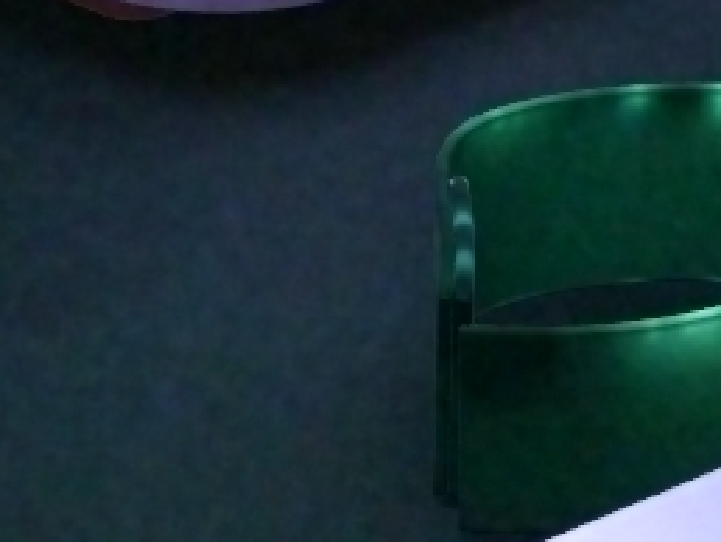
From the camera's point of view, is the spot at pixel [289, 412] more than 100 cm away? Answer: No
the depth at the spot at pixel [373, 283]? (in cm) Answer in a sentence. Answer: I'd estimate 53.3 cm.
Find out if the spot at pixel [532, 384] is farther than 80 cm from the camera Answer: No
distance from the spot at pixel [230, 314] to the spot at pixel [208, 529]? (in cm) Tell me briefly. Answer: Roughly 3.6 cm in a straight line.
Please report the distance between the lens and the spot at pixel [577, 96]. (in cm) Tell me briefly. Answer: Roughly 52.1 cm.
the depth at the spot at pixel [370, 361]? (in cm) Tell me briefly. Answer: Close to 52.1 cm.
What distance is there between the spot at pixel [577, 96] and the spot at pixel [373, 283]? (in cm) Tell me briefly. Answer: 2.7 cm or so.
